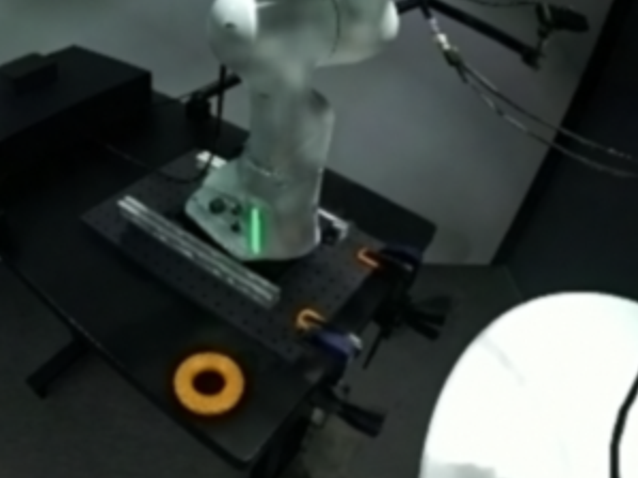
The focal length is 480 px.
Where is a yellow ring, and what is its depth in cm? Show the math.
Pixel: (182, 389)
Opposite edges: (175, 383), (243, 383)
Apparent size = 243 − 175 = 68 px
True size ≈ 8.6 cm
Depth = focal length × true size / apparent size = 480 × 8.6 / 68 = 60.7 cm
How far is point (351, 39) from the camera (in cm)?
50.7
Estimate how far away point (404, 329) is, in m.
2.126
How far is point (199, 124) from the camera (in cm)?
105.9
